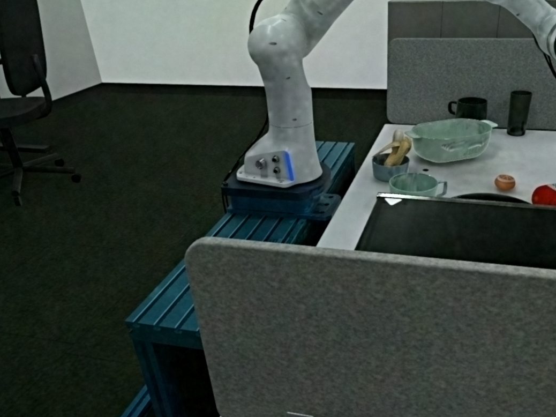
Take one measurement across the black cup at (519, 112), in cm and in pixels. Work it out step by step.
True size ≈ 16.3 cm
Edges: (517, 136), (521, 90)
Size in pixels = √((521 - 517)² + (136 - 90)²) = 46 px
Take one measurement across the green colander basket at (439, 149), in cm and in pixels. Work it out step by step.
True size ≈ 24.5 cm
Edges: (413, 145), (490, 135)
Size in pixels = √((490 - 413)² + (145 - 135)²) = 78 px
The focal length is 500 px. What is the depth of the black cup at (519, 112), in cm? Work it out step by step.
Depth = focal length · true size / size in pixels = 500 · 16.3 / 46 = 177.2 cm
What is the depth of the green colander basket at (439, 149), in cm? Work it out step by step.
Depth = focal length · true size / size in pixels = 500 · 24.5 / 78 = 157.1 cm
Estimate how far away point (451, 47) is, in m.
1.80
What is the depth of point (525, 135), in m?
1.82
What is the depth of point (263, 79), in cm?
116.0
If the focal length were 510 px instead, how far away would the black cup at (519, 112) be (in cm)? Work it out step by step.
Depth = focal length · true size / size in pixels = 510 · 16.3 / 46 = 180.7 cm
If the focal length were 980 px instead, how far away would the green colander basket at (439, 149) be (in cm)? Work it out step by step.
Depth = focal length · true size / size in pixels = 980 · 24.5 / 78 = 307.8 cm
